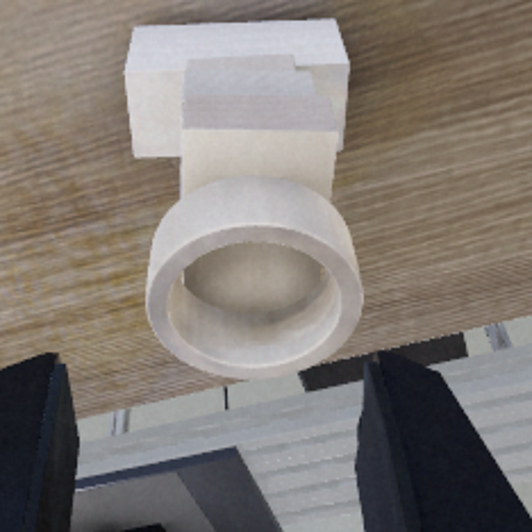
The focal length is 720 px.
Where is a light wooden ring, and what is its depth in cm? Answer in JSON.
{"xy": [278, 346], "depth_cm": 15.3}
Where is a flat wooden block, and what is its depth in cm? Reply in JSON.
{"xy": [280, 151], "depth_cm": 13.9}
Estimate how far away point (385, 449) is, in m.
0.106
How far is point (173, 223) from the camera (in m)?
0.140
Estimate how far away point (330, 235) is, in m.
0.134
